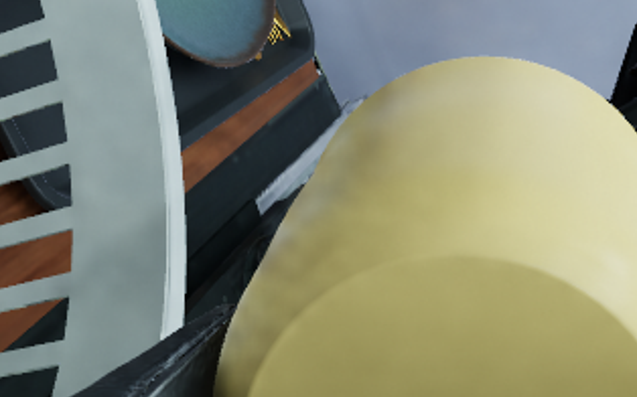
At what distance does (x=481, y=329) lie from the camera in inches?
4.32

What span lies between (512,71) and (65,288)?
7.18 inches

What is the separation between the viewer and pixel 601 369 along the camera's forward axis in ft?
0.354

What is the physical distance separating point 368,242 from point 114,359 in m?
0.200

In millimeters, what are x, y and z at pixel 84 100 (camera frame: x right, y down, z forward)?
(-77, -34, 329)

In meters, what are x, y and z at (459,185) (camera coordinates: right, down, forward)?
(0.018, -0.002, 0.115)

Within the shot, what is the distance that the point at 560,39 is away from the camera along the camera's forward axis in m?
0.783

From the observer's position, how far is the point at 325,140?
773 millimetres

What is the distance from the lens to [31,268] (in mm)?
482

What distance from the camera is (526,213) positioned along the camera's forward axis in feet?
0.364

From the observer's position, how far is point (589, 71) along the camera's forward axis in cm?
78.5

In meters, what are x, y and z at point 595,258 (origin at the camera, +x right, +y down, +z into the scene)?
(0.033, 0.007, 0.108)

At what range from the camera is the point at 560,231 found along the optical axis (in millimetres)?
110

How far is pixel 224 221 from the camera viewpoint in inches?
24.73
